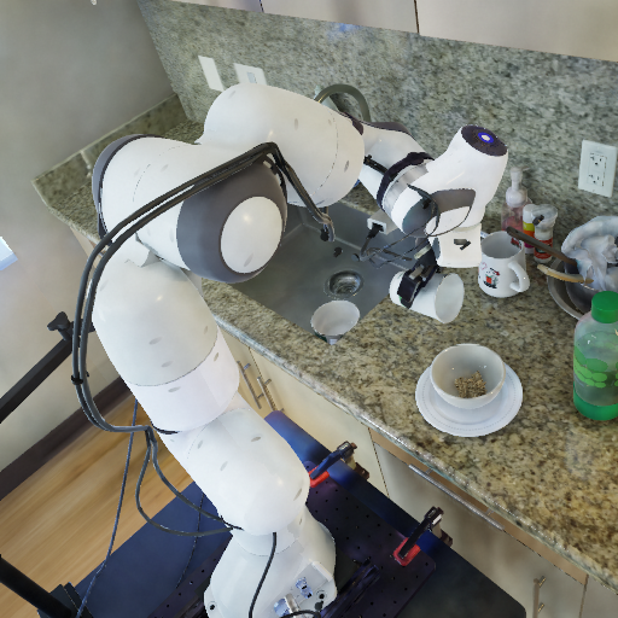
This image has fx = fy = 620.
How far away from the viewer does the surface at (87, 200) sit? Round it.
Close to 2.0 m.
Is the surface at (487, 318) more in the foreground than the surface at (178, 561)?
No.
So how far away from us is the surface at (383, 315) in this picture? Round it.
Maybe 1.3 m.
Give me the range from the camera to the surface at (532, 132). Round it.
1.2 m or so.
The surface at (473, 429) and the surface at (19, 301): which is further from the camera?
The surface at (19, 301) is the more distant one.
